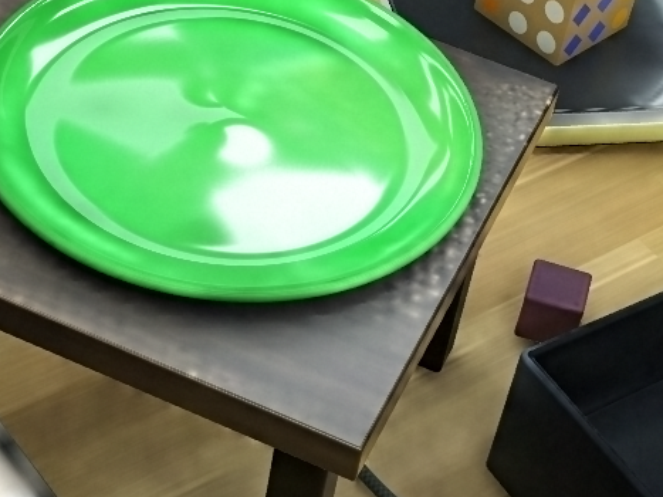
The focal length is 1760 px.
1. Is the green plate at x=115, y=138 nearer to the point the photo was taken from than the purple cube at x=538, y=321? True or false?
True
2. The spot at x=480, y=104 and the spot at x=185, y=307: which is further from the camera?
spot at x=480, y=104
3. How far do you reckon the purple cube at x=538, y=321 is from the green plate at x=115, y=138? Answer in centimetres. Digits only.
24
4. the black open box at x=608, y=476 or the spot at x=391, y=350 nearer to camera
spot at x=391, y=350
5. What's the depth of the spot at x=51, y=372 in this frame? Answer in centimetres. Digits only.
71
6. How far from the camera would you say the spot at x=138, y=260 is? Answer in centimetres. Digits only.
55
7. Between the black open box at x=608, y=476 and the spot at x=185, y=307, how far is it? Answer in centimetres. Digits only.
18
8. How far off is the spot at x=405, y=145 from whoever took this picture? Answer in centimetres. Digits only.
61
